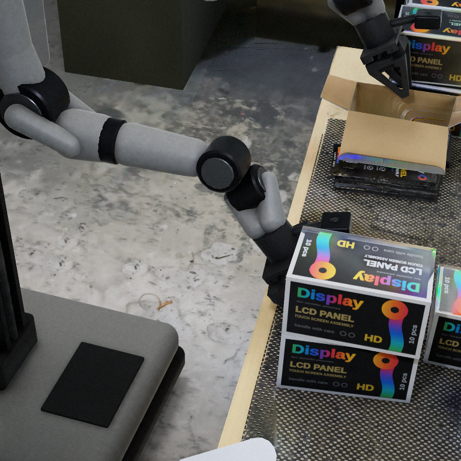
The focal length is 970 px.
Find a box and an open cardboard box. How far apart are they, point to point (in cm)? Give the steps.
Box: pixel (394, 278), depth: about 120.3 cm
Open cardboard box: pixel (405, 144), depth: about 162.9 cm
Gap in the image plane: about 21.2 cm
Depth gap = 162.9 - 120.3 = 42.6 cm
Straight-line distance = sqrt(gap in the image plane^2 + depth gap^2) = sqrt(21.2^2 + 42.6^2) = 47.6 cm
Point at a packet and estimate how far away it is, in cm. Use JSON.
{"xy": [421, 191], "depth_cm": 163.4}
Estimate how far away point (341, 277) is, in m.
1.197
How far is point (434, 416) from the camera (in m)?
1.299
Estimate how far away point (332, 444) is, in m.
1.254
